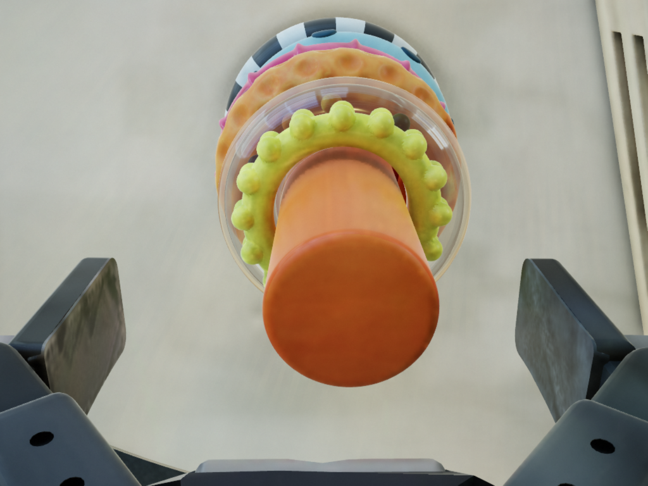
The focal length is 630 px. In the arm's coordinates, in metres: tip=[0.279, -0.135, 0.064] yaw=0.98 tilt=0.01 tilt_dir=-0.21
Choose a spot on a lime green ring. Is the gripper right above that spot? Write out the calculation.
Lime green ring: pixel (285, 150)
Spot straight below the gripper: (321, 131)
Error right in the image ≈ -0.011 m
Error up in the image ≈ 0.019 m, after correcting for the viewing angle (in raw pixels, the point is below the landing spot)
Image right, in the arm's axes = (cos(yaw), sin(yaw)) = (cos(0.98), sin(0.98)) = (0.557, 0.830)
Image up, in the arm's axes = (-sin(yaw), cos(yaw)) = (-0.830, 0.557)
Move = error right × image right + error up × image up = -0.011 × (0.557, 0.830) + 0.019 × (-0.830, 0.557) = (-0.022, 0.001) m
Goal = tip + move = (0.279, -0.135) + (-0.022, 0.001) = (0.257, -0.134) m
Distance to move = √((-0.022)² + 0.001²) = 0.022 m
Lined up (within 0.02 m)? 0.022 ≥ 0.02, so no
